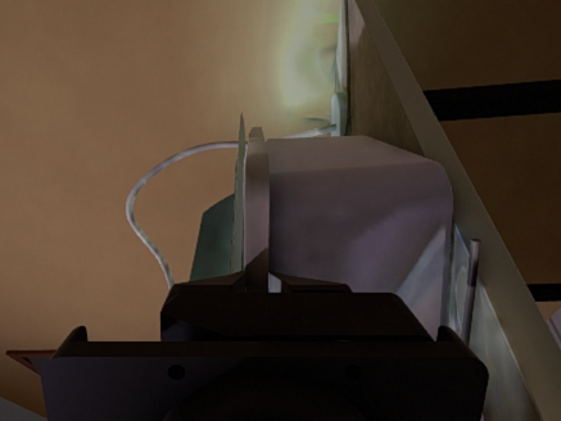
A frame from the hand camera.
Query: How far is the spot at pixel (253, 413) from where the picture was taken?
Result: 73 mm.
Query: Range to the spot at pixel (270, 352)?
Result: 86 mm.
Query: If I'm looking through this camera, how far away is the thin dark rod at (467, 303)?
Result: 192 mm.
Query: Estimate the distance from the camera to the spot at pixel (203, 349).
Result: 85 mm.
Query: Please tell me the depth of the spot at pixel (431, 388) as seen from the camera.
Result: 89 mm.
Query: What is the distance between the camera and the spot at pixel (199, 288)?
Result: 111 mm.
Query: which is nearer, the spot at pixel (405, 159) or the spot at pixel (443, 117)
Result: The spot at pixel (405, 159).
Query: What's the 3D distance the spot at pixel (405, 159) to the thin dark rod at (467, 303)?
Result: 86 mm.
